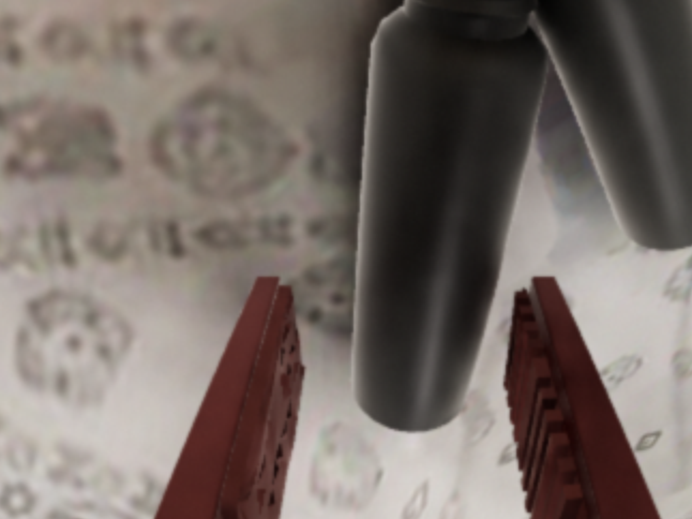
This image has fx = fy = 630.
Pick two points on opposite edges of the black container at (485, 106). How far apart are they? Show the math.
Real size ≈ 2.2 cm
Edge pixels: (362, 169), (522, 183)
Apparent size = sqrt((522 - 362)^2 + (183 - 169)^2) = 161 px
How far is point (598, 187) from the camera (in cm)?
11.9
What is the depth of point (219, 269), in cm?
10.4
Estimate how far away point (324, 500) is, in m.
0.134
